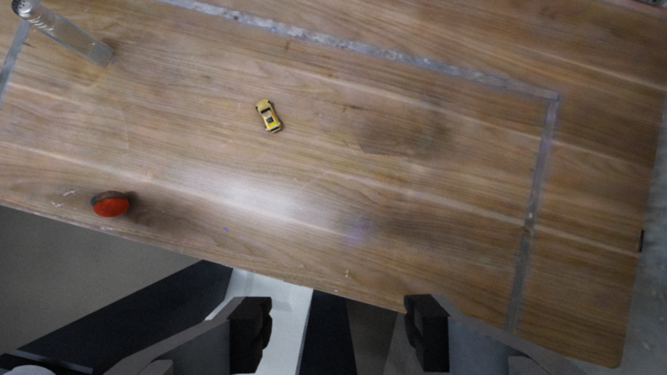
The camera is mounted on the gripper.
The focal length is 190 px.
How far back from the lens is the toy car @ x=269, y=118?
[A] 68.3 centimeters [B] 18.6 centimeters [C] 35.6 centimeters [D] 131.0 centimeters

[C]

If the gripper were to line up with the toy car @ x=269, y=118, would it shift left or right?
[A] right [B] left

[B]

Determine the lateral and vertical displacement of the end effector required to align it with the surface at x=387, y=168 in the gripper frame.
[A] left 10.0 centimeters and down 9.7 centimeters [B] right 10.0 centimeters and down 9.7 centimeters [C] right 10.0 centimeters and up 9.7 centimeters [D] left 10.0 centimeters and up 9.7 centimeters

[C]

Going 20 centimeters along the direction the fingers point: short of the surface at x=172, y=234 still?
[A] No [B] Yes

[B]

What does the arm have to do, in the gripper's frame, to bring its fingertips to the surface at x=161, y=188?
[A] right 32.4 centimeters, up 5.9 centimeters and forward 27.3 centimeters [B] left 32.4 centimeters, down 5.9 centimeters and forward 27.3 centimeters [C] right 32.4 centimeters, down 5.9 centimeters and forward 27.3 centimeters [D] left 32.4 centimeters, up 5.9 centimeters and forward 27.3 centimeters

[D]

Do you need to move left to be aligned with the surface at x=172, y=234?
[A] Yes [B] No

[A]

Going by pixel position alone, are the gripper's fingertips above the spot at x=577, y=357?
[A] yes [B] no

[A]

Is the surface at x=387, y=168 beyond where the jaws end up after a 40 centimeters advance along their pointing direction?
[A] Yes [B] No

[B]

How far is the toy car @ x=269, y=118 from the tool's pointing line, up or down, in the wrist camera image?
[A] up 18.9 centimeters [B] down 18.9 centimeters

[A]

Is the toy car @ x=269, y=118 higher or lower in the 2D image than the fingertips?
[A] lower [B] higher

[B]

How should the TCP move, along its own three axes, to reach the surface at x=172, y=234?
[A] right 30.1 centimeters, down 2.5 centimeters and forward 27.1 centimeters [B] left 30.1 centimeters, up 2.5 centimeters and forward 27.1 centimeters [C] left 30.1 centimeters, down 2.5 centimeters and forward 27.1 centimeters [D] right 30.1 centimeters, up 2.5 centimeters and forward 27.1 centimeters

[C]

